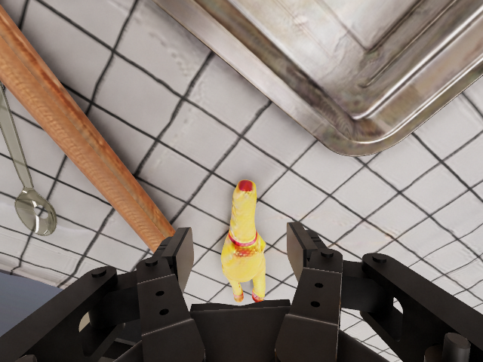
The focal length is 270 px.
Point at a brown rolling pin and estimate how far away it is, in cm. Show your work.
Position in the image: (87, 147)
Opposite edges: (56, 144), (89, 119)
Span in the image = √((89 − 56)² + (144 − 119)²) = 41 px
Real span ≈ 2.5 cm
Distance = focal length × real span / span in the image = 270 × 2.5 / 41 = 16.5 cm
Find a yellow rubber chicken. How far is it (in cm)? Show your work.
Position in the image: (245, 243)
Opposite edges: (224, 240), (263, 240)
Span in the image = 263 − 224 = 39 px
Real span ≈ 3.5 cm
Distance = focal length × real span / span in the image = 270 × 3.5 / 39 = 24.2 cm
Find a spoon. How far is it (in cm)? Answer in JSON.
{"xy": [7, 124], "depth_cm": 18.1}
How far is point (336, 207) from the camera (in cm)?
23.8
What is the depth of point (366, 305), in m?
0.102
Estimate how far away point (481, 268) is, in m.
0.294
